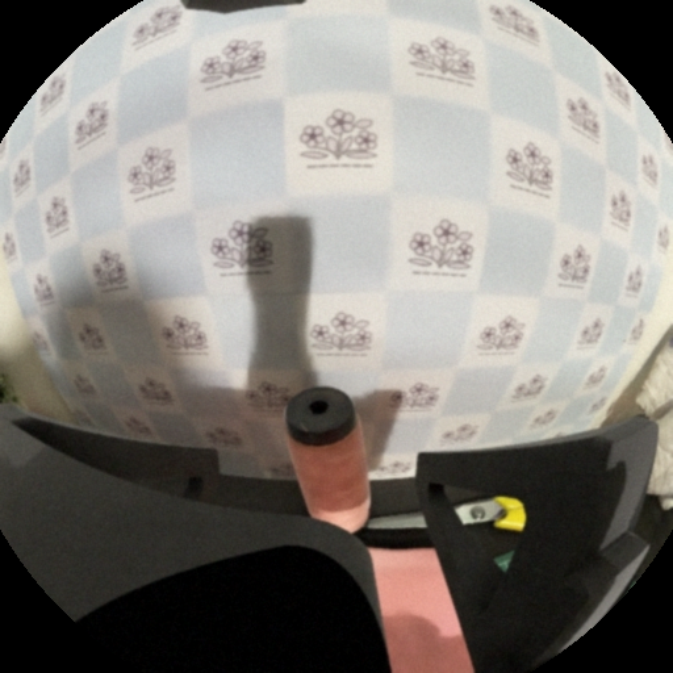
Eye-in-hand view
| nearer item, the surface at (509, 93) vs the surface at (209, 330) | The surface at (509, 93) |
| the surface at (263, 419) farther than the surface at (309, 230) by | 2.4 inches |
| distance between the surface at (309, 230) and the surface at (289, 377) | 3.1 inches |
